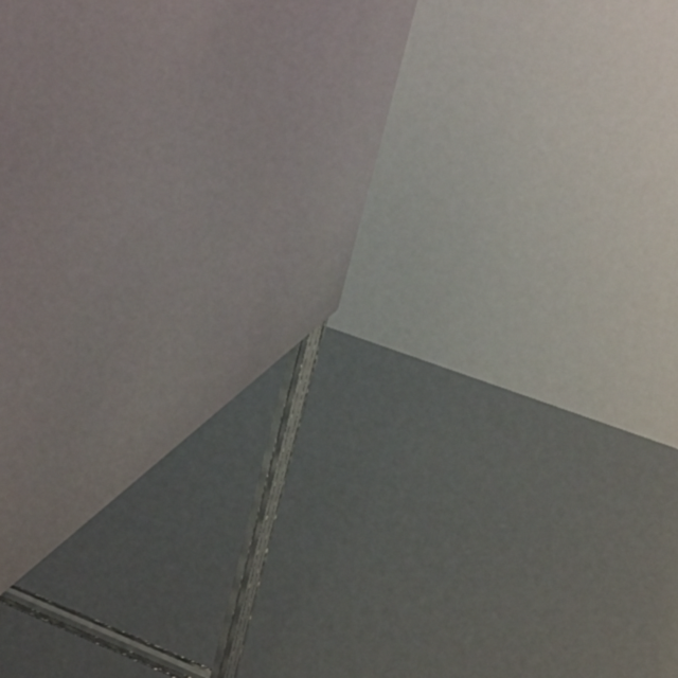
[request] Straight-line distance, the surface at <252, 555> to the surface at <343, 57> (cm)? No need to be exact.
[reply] 70 centimeters
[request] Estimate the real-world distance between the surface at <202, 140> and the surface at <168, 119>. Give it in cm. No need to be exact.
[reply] 7 centimeters
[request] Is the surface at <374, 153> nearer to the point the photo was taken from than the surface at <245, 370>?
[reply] no
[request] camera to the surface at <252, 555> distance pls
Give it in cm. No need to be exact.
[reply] 152 centimeters
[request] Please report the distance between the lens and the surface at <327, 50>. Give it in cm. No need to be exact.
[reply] 103 centimeters
